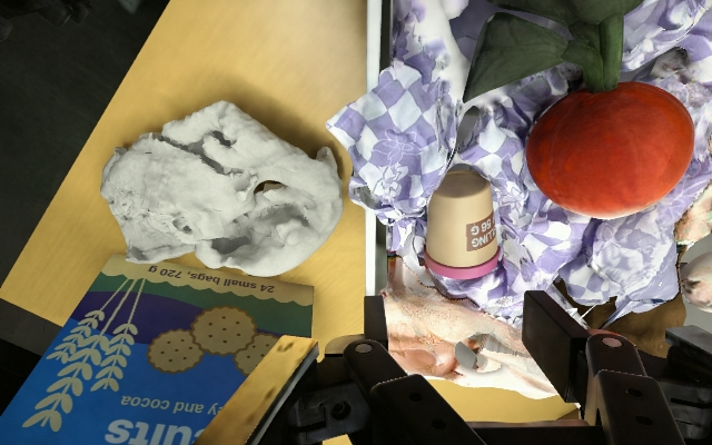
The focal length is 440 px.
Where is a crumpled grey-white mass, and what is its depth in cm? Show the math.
Location: (161, 209)
Opposite edges: (102, 173), (342, 198)
Span in pixels = √((342 - 102)² + (198 - 173)²) = 241 px
Real span ≈ 21.7 cm
Distance = focal length × real span / span in pixels = 440 × 21.7 / 241 = 39.6 cm
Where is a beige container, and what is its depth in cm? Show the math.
Location: (471, 230)
Opposite edges: (461, 169), (461, 266)
Span in pixels = 266 - 169 = 97 px
Real span ≈ 6.3 cm
Distance = focal length × real span / span in pixels = 440 × 6.3 / 97 = 28.6 cm
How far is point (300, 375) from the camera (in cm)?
10.8
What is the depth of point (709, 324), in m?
0.36
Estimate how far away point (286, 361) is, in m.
0.11
